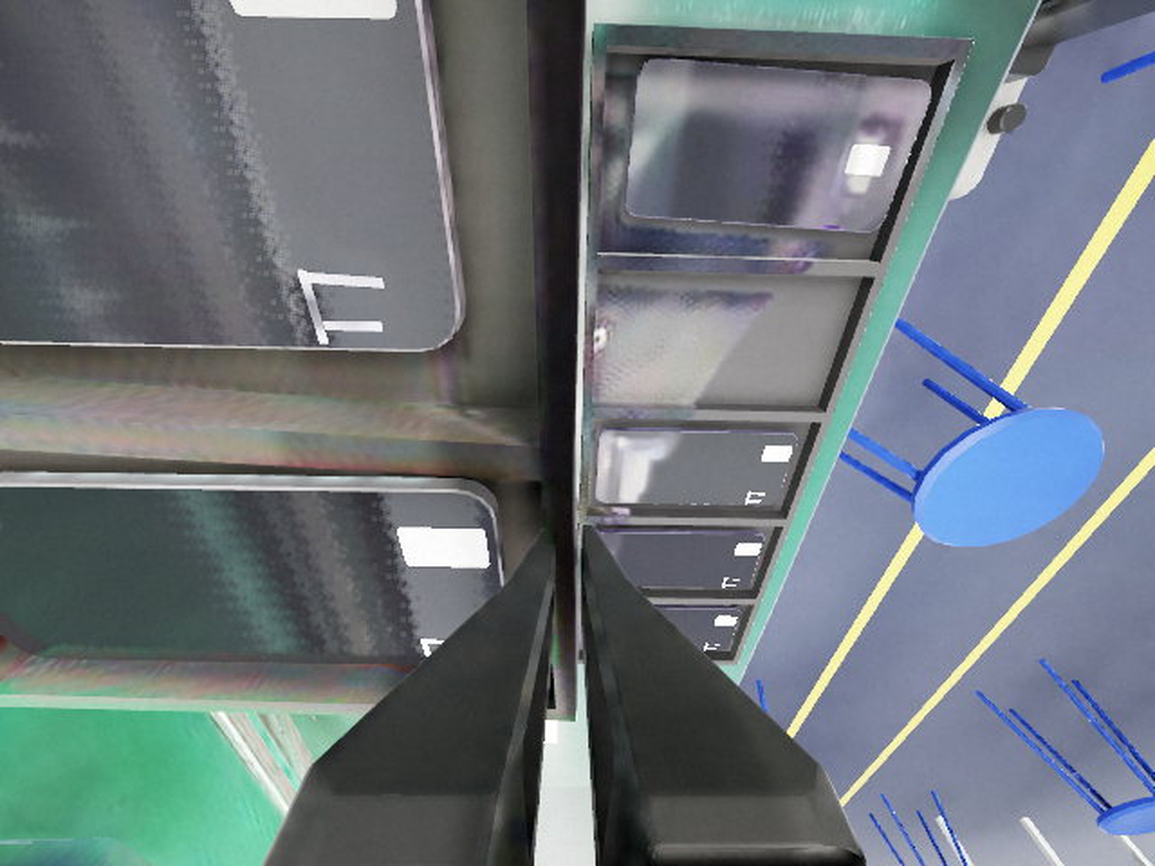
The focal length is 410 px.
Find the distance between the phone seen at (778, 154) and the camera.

around 23.6 cm

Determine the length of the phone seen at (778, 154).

around 16.2 cm

